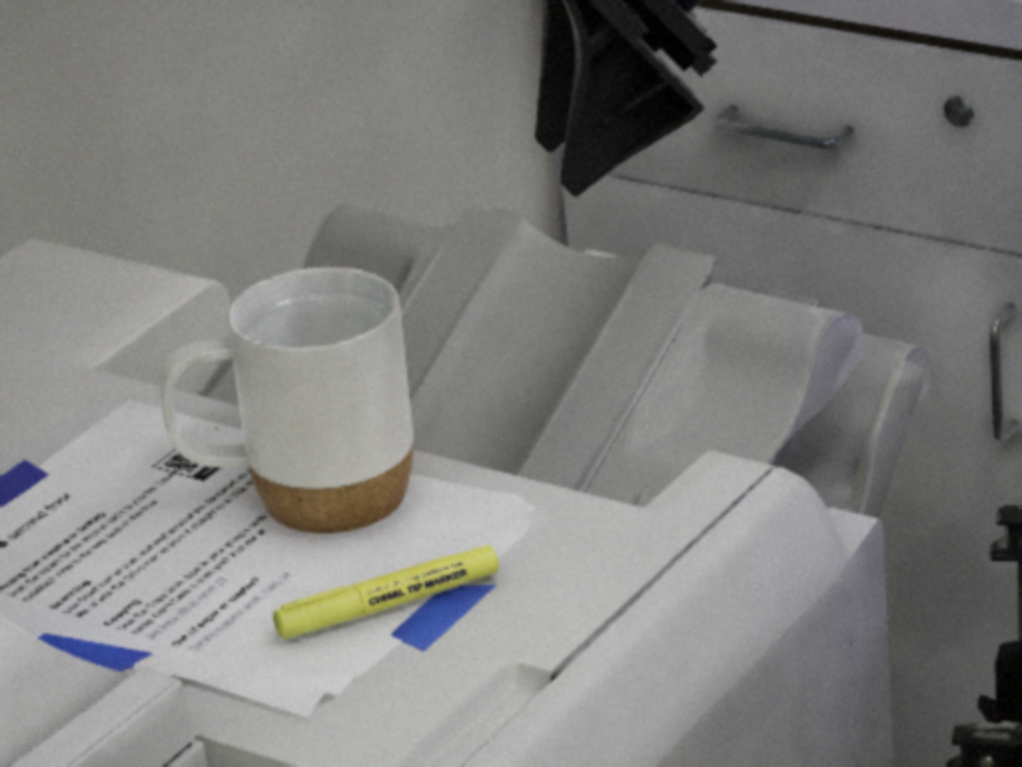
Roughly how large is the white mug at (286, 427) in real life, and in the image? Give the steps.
Actual span: about 13.1 cm
Edges: (272, 277), (297, 529)
Span in pixels = sqrt((297 - 272)^2 + (529 - 277)^2) = 253 px
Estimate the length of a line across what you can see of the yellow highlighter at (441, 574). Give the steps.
Actual span: about 7.4 cm
Edges: (361, 599), (496, 557)
Span in pixels = sqrt((496 - 361)^2 + (599 - 557)^2) = 141 px
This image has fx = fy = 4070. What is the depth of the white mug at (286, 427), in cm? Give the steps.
Depth = focal length * actual span / span in pixels = 4070 * 13.1 / 253 = 210.7 cm
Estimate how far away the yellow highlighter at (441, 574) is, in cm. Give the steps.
Depth = focal length * actual span / span in pixels = 4070 * 7.4 / 141 = 213.6 cm
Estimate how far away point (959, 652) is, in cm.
327.9
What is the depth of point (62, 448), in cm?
221.0
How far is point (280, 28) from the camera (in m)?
2.95
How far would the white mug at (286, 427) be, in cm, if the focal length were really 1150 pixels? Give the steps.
Depth = focal length * actual span / span in pixels = 1150 * 13.1 / 253 = 59.5 cm
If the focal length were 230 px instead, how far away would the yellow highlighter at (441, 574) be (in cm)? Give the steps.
Depth = focal length * actual span / span in pixels = 230 * 7.4 / 141 = 12.1 cm
